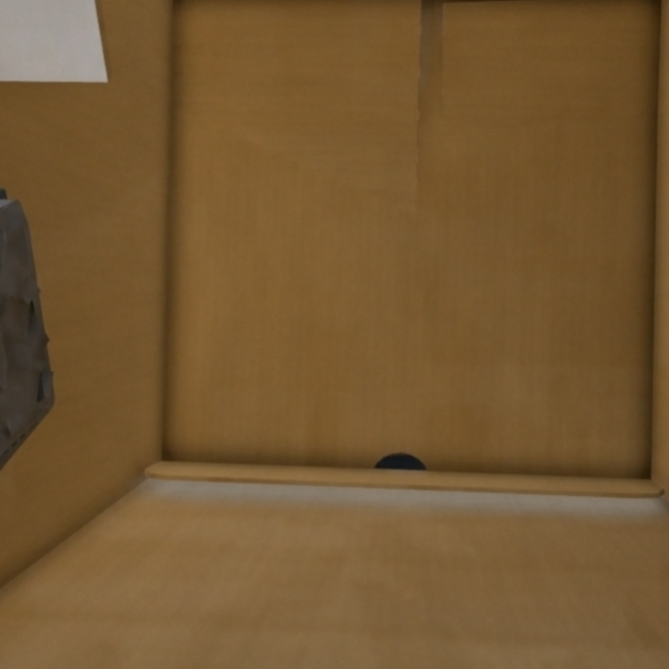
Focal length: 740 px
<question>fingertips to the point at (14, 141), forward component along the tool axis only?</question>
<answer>Only counting the approach direction, the point at (14, 141) is forward of the fingertip plane by 9.1 cm.</answer>
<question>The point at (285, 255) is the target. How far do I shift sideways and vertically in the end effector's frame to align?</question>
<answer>In the gripper frame, pointing the fingers straight at the point at (285, 255) calls for a shift of 3.8 cm left and 5.4 cm down.</answer>
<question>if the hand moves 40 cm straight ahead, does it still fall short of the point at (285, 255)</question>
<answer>Nope.</answer>
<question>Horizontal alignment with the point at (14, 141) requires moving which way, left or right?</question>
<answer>The side of the gripper that the point at (14, 141) is on is the left.</answer>
